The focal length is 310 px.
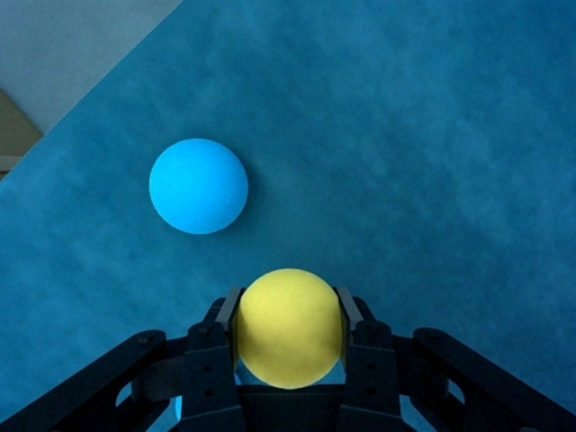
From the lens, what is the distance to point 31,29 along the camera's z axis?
0.883 m

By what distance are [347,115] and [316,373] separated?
0.587 feet

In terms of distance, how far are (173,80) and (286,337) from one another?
20.0cm

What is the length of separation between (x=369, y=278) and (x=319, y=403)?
0.186m

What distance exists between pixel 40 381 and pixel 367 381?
0.316 meters

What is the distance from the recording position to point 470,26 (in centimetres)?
22.1

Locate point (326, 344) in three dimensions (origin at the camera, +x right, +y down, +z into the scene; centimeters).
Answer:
(1.5, 4.9, 11.8)

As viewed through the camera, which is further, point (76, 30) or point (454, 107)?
point (76, 30)

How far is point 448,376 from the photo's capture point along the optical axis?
0.088 m

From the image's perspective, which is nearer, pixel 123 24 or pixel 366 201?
pixel 366 201

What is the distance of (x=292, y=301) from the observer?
4.69 inches

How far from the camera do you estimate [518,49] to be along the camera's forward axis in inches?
8.82

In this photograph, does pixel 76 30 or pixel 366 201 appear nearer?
pixel 366 201

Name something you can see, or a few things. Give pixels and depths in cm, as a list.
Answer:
- small yellow ball (284, 332): 11.4 cm
- large blue ball (186, 170): 17.7 cm

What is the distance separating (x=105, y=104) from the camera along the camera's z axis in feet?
0.751

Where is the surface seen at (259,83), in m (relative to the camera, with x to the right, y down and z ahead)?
(-0.021, -0.097, 0.227)

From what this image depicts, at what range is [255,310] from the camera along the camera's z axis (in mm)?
121

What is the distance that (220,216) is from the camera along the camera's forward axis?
0.624 feet
